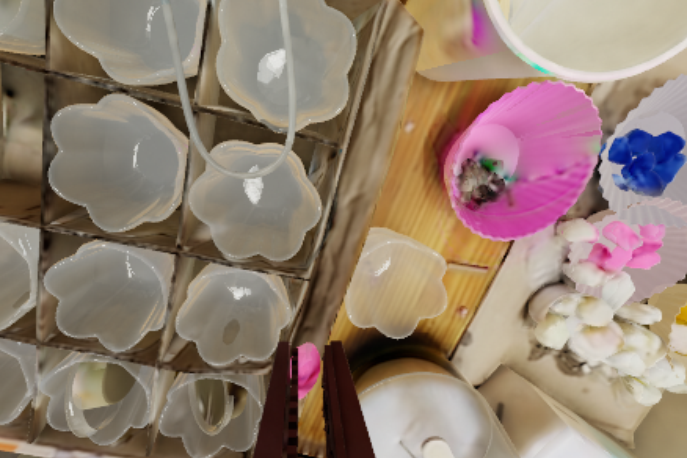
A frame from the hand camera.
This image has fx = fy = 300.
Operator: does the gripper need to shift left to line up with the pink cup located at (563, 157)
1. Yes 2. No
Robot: 2. No
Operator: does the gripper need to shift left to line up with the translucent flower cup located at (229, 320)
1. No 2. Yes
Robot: 2. Yes
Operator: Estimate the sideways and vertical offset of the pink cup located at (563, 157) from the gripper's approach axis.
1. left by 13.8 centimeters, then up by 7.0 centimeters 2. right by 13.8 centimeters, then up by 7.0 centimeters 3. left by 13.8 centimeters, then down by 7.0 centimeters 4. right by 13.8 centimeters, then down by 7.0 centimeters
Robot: 2. right by 13.8 centimeters, then up by 7.0 centimeters
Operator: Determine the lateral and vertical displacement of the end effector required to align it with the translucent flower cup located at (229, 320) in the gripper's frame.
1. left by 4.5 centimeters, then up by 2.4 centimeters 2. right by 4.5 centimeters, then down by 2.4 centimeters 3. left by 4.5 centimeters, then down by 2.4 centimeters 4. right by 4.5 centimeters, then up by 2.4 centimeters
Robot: 3. left by 4.5 centimeters, then down by 2.4 centimeters
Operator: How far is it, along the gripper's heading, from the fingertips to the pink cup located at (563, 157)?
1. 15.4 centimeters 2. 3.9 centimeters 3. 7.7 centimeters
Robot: 3. 7.7 centimeters
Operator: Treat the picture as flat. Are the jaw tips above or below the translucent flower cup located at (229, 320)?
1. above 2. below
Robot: 2. below
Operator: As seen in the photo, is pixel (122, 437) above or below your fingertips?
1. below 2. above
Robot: 1. below
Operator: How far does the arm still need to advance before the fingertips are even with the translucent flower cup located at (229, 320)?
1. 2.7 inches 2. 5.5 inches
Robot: 1. 2.7 inches
